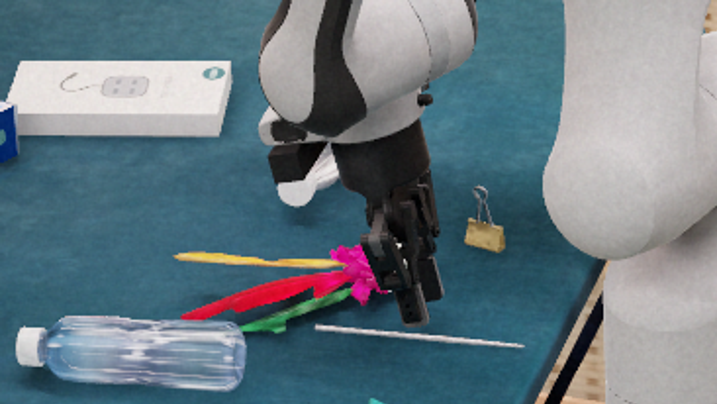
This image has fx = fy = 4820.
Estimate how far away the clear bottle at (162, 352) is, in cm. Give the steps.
Real size ≈ 16.8 cm
Edges: (37, 345), (244, 358)
Size in pixels = √((244 − 37)² + (358 − 345)²) = 207 px
Distance from the camera = focal length × real size ÷ size in pixels = 4820 × 16.8 ÷ 207 = 391.2 cm
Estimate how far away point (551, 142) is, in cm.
427.5
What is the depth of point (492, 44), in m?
4.46
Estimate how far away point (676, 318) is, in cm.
350.1
